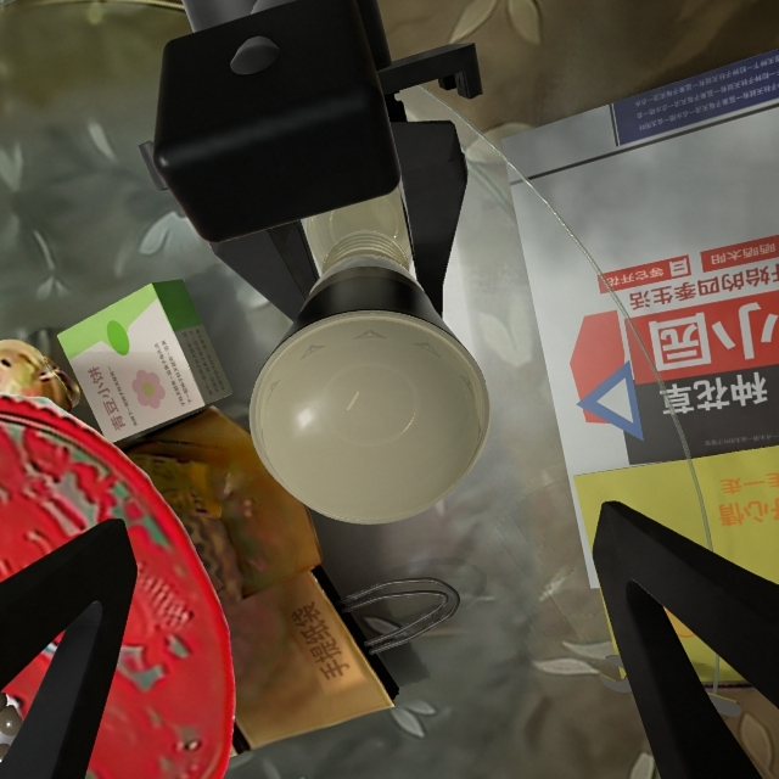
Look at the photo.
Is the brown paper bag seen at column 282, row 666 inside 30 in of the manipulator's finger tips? yes
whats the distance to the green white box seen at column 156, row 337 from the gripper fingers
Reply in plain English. Distance from the claw tips to the green white box is estimated at 12.8 in.
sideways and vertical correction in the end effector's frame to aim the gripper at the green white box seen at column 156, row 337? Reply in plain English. To line the gripper up with the green white box seen at column 156, row 337 in its own frame, it should move 5.4 in left and 3.3 in down.
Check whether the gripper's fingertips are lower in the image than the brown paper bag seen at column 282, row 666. No.
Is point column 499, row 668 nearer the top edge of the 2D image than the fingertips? No.
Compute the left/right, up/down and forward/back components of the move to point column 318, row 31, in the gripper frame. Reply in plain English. The hand-frame displacement from the fingertips to point column 318, row 31 is 0.3 in left, 3.3 in up and 1.7 in forward.
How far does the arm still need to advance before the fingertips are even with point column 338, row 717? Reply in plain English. The forward offset of point column 338, row 717 from the gripper's fingertips along the gripper's pointing direction is 7.3 in.
